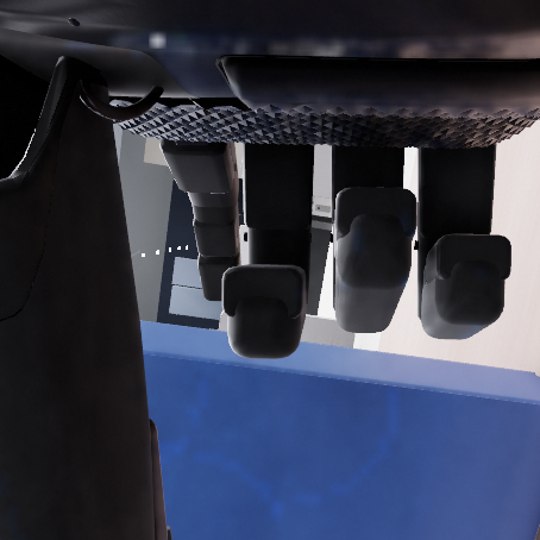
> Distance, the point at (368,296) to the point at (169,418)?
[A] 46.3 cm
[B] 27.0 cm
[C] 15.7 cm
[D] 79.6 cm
C
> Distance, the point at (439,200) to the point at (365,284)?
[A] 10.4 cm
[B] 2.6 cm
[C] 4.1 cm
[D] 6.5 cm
C
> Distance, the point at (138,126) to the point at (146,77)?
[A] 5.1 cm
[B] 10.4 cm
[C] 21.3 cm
A
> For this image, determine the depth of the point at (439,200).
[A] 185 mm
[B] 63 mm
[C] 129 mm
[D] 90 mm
C
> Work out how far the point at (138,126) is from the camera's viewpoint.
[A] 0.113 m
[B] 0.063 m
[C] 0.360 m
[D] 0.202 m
A
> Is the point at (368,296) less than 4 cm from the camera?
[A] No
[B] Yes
A
